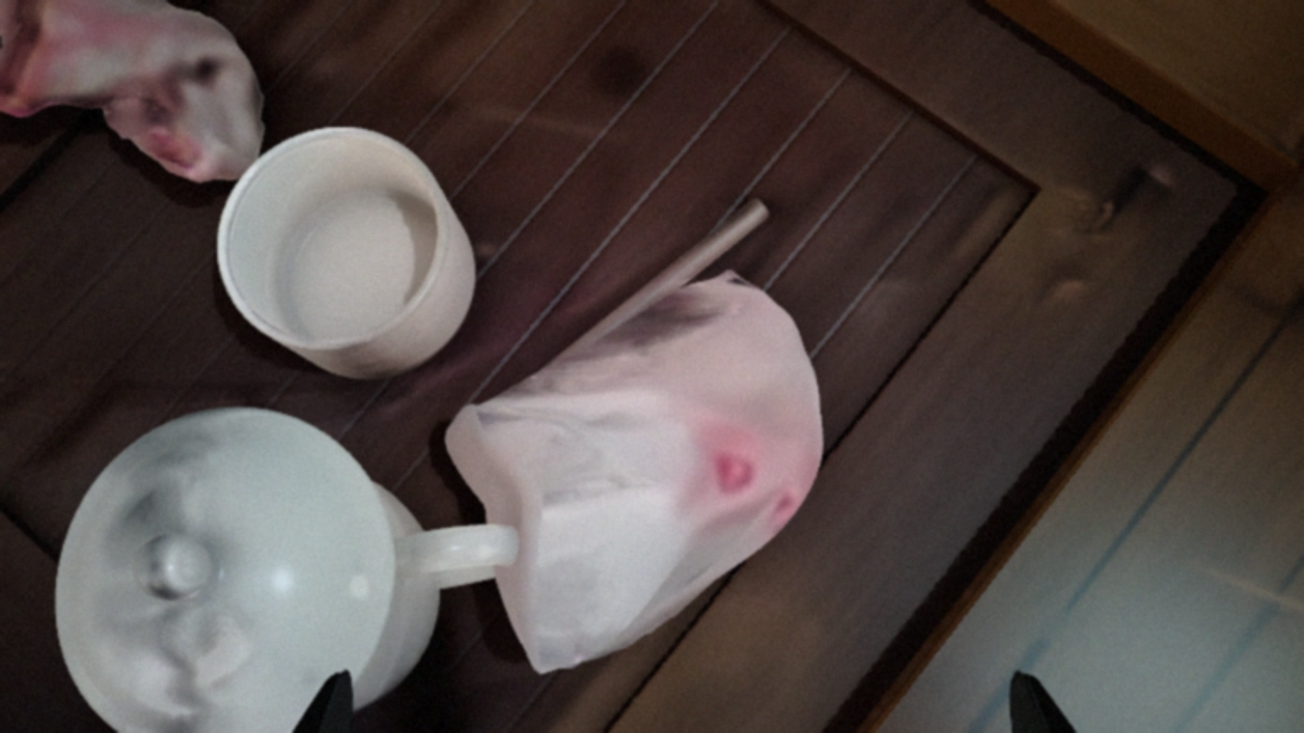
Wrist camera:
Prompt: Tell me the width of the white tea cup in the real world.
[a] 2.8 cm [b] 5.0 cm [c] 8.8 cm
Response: [c]

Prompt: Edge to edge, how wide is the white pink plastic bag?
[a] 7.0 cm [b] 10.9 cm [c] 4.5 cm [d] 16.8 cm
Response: [b]

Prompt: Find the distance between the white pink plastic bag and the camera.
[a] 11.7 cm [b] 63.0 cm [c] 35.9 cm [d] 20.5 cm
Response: [c]

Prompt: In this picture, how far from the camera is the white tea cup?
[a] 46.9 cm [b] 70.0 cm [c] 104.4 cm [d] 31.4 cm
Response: [a]

